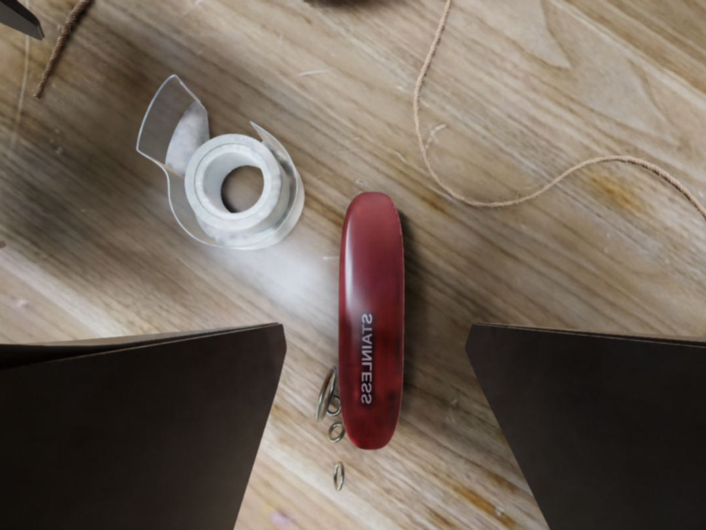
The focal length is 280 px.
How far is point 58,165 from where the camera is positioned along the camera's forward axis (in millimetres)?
150

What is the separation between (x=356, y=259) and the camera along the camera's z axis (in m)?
0.12

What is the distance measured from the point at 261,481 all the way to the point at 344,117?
19.7cm

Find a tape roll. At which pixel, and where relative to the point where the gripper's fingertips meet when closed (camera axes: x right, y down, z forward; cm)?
[166, 136], offset (-10.2, -8.8, 5.2)

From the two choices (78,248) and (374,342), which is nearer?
(374,342)

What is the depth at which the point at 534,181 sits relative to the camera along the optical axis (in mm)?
151

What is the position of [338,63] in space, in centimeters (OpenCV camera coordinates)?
(-0.7, -10.6, 15.0)

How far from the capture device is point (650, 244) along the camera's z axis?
15.1 centimetres

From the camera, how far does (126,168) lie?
0.15 m

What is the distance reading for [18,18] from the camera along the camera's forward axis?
9.3 centimetres

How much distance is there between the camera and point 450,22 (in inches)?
5.91

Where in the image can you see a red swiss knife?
(367, 271)

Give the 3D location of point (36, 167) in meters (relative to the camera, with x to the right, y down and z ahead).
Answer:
(-0.166, -0.051, 0.150)

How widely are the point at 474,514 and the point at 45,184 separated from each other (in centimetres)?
28.5

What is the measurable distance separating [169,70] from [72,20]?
0.05m

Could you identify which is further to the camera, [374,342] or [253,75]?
[253,75]

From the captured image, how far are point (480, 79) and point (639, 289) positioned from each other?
139mm

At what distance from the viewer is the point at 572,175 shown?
0.15 meters
